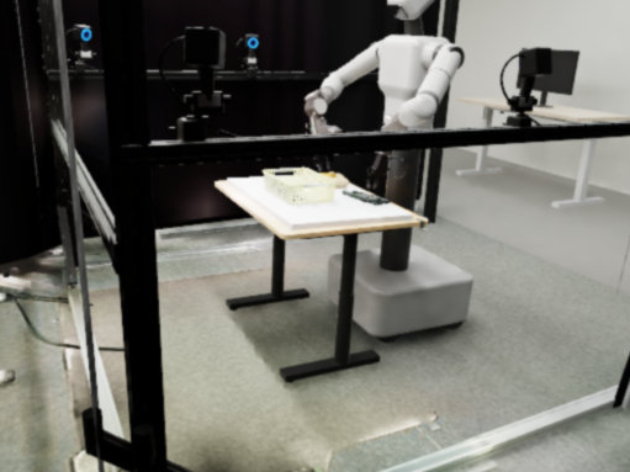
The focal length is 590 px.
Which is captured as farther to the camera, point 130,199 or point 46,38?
point 46,38

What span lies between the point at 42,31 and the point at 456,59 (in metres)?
1.887

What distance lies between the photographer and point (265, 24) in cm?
324.7

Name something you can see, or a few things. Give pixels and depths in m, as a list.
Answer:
- green plastic basket (308, 190): 2.447 m

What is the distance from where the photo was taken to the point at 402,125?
2.188 meters

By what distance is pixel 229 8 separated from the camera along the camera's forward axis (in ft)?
10.270

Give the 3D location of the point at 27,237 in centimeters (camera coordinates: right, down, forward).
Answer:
(-155.6, 0.6, 318.7)

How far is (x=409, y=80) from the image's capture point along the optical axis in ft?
7.372

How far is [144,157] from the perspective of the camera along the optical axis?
108.3 cm

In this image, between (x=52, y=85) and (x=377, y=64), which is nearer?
(x=377, y=64)

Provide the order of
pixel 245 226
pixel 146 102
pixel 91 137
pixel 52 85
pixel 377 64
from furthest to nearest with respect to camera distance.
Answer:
pixel 245 226
pixel 91 137
pixel 52 85
pixel 377 64
pixel 146 102

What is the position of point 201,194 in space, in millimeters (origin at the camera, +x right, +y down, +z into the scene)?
(-654, -242, 3389)

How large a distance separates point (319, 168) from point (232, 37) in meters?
1.116

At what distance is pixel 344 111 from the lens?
11.976 feet

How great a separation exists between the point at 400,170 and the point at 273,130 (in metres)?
1.227

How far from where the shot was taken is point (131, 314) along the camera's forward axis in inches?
45.88

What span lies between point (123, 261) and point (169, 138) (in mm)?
2186

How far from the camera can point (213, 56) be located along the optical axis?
1.075 m
